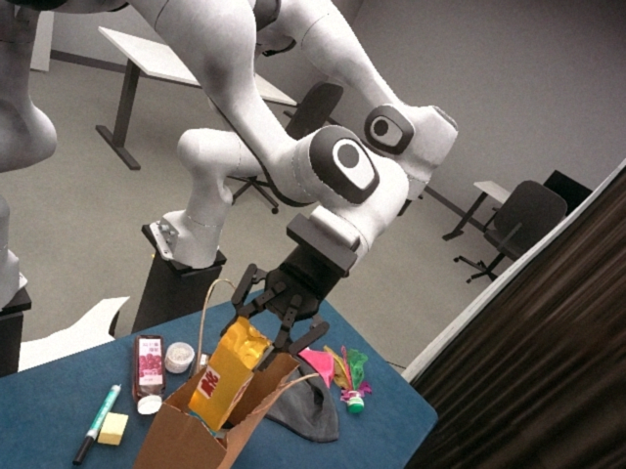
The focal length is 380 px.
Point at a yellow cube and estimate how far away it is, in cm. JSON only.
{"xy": [109, 429], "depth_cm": 63.0}
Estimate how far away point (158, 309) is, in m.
1.142
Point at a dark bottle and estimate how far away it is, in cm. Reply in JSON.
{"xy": [151, 364], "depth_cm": 74.8}
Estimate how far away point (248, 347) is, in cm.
44.1
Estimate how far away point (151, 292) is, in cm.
115.9
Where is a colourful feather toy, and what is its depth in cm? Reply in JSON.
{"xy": [344, 374], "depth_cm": 98.5}
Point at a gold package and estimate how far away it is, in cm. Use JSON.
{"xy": [209, 400], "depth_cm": 48.9}
